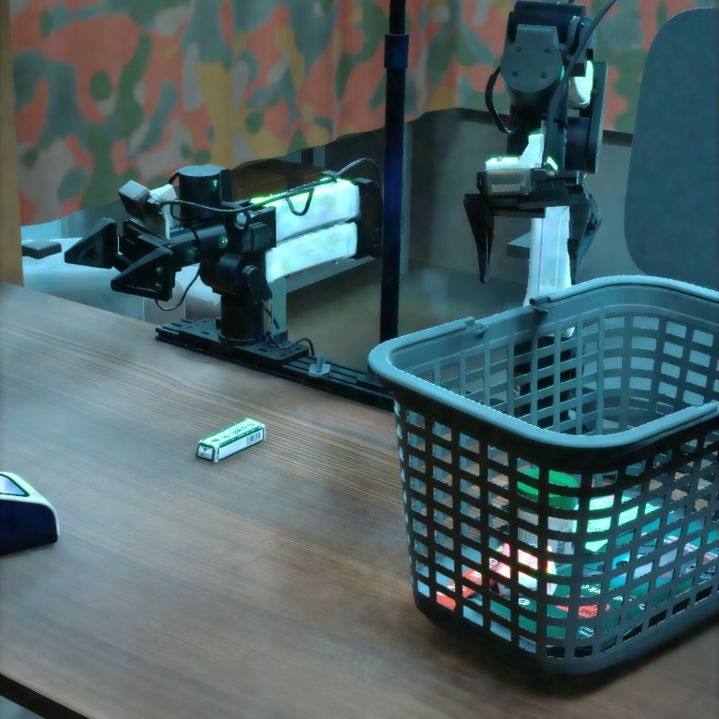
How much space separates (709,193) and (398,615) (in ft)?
5.838

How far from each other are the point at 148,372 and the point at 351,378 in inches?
11.53

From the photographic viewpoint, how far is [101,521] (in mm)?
1723

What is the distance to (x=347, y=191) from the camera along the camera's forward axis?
7.417 feet

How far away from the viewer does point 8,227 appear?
252.3 cm

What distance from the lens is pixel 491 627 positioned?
1.472m

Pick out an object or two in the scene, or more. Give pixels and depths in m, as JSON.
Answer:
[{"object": "grey plastic basket", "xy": [550, 666], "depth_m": 1.386}]

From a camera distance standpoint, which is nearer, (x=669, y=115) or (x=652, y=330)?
(x=652, y=330)

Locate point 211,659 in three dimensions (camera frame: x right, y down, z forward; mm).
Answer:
(-141, 284, 1458)

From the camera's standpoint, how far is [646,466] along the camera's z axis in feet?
4.345

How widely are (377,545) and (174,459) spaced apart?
330mm

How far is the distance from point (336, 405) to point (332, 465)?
0.192m

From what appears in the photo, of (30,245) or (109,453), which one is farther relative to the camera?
(30,245)

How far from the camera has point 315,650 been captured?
4.846ft

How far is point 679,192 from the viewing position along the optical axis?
3115 millimetres

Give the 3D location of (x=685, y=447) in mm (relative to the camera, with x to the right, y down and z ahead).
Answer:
(354, 95, 1669)

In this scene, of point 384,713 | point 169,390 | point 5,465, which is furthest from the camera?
point 169,390

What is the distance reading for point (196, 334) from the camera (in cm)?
222.0
